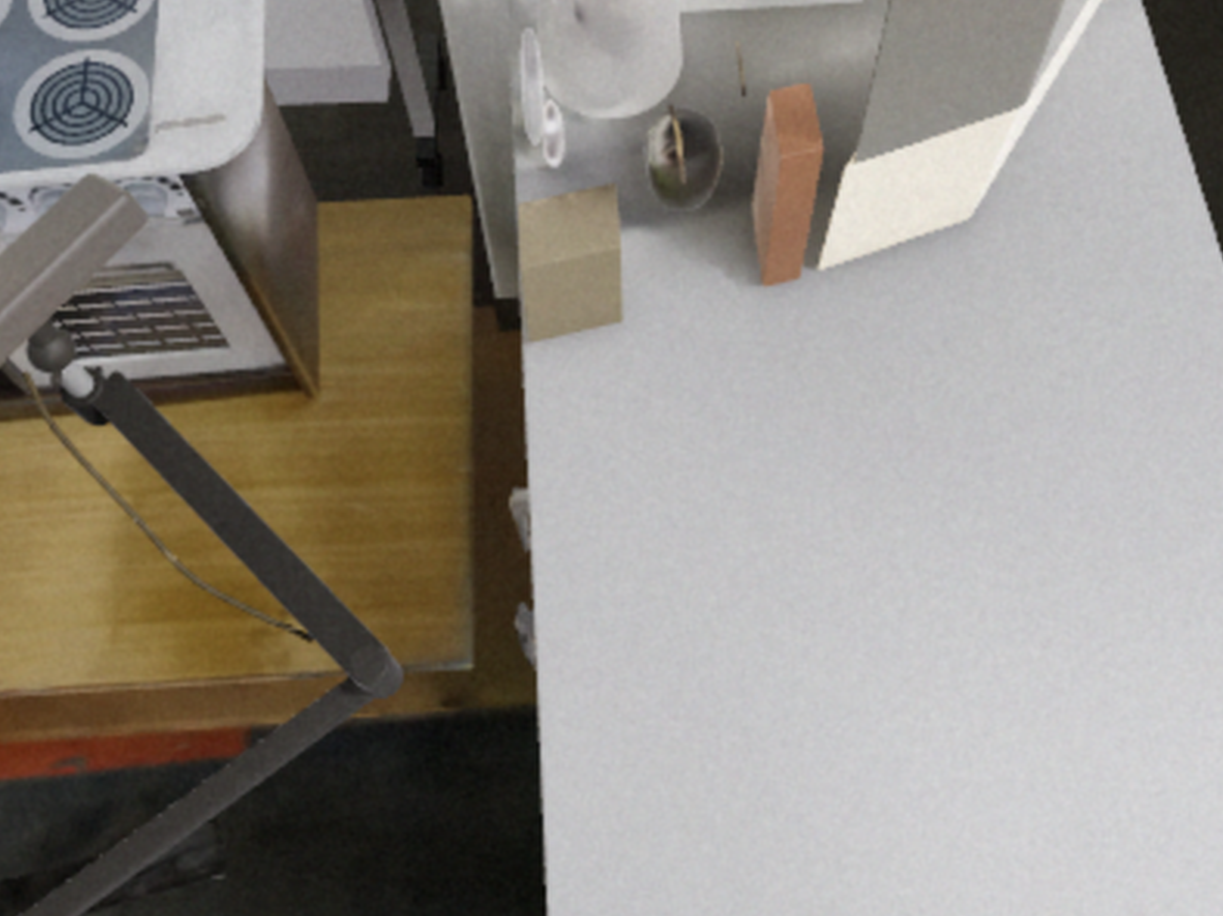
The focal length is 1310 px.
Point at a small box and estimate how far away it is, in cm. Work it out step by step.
Location: (572, 274)
Opposite edges: (522, 267), (620, 258)
Size in pixels = sqrt((620 - 522)**2 + (267 - 258)**2) = 98 px
Actual size ~ 5.8 cm
Depth = focal length * actual size / size in pixels = 1310 * 5.8 / 98 = 77.5 cm
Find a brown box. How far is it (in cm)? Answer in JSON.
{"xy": [783, 240], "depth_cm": 79.6}
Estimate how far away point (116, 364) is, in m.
1.472
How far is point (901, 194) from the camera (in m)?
0.790
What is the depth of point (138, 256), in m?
1.272
